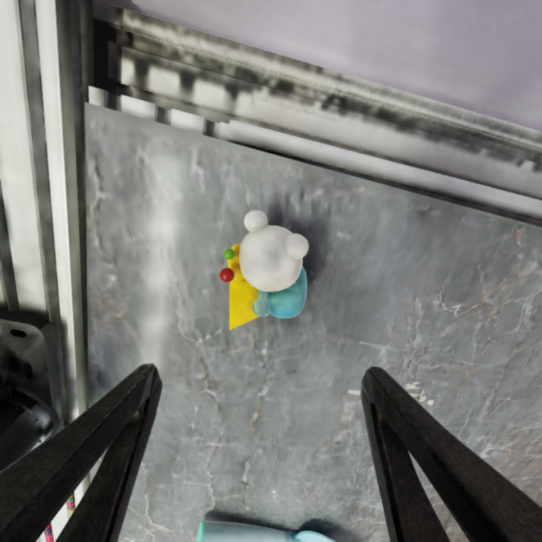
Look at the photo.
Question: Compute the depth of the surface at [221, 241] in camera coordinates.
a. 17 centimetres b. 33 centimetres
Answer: a. 17 centimetres

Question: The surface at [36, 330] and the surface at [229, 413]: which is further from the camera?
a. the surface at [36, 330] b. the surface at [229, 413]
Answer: b. the surface at [229, 413]

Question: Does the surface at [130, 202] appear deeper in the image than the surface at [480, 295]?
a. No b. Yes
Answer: a. No

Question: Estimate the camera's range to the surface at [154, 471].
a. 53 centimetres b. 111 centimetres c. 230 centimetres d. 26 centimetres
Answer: d. 26 centimetres

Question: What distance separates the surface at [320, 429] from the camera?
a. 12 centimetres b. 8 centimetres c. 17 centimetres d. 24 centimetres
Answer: d. 24 centimetres

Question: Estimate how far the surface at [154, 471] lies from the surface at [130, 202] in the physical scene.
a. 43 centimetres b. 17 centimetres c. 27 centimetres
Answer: c. 27 centimetres

